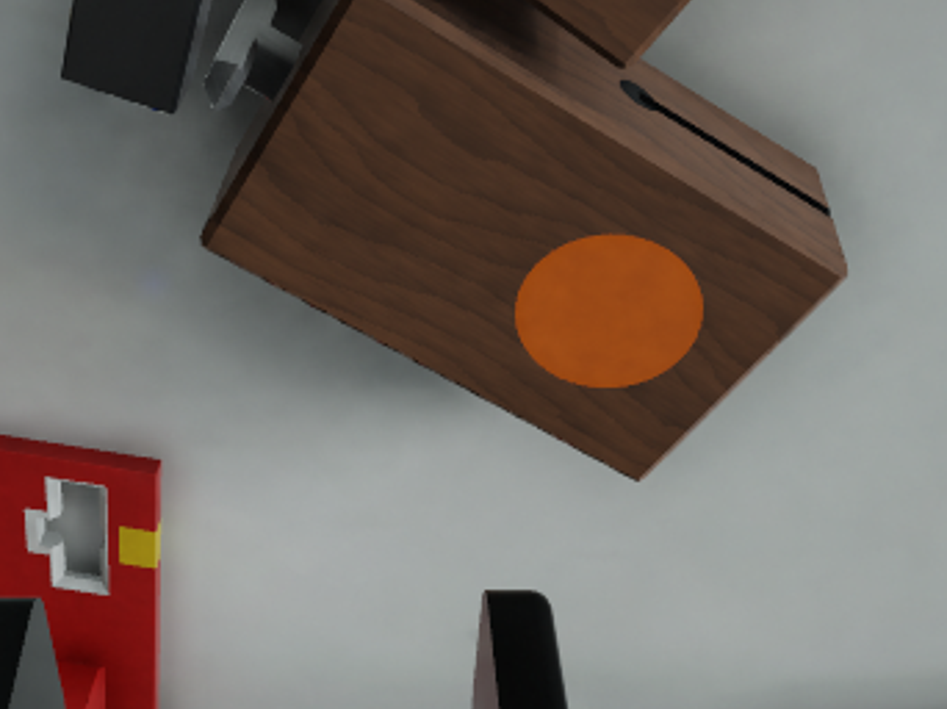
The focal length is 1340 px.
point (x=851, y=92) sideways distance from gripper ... Right: 88 mm
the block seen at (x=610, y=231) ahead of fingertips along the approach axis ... 76 mm
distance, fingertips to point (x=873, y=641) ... 192 mm
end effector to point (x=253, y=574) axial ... 113 mm
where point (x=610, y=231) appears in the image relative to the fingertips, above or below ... Above
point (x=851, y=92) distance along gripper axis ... 104 mm
